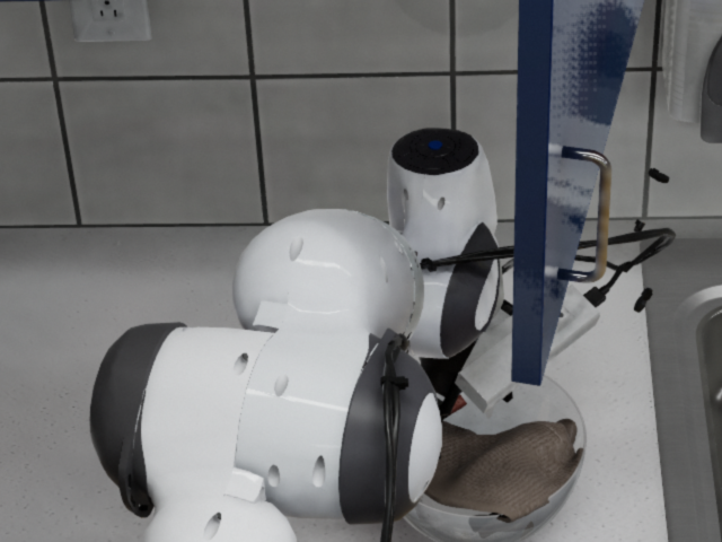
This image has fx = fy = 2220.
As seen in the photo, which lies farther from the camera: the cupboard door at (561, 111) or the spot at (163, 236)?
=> the spot at (163, 236)
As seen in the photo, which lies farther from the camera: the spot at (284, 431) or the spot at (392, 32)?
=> the spot at (392, 32)
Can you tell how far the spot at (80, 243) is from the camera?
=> ~2.37 meters
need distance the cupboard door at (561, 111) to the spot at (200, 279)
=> ~1.06 meters
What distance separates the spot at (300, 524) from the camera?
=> ~2.08 meters
